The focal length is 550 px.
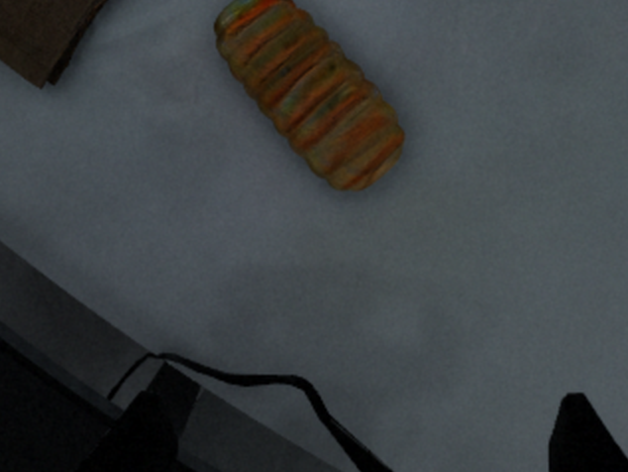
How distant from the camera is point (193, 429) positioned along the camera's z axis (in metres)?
1.141

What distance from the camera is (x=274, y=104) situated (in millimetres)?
336

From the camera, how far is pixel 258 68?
1.077 ft

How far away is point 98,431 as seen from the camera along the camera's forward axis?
0.298 meters

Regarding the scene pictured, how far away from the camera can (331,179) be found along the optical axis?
1.145ft

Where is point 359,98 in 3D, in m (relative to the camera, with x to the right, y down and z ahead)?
(0.027, -0.085, 0.333)

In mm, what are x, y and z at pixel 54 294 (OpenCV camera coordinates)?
(-436, 86, 856)

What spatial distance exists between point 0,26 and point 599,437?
0.416m

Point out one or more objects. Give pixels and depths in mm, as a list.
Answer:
- long bread (250, 28): 325 mm

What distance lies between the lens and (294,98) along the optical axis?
0.331 meters

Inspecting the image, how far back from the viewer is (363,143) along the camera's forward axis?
13.23 inches

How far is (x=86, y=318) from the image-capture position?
33.92 inches
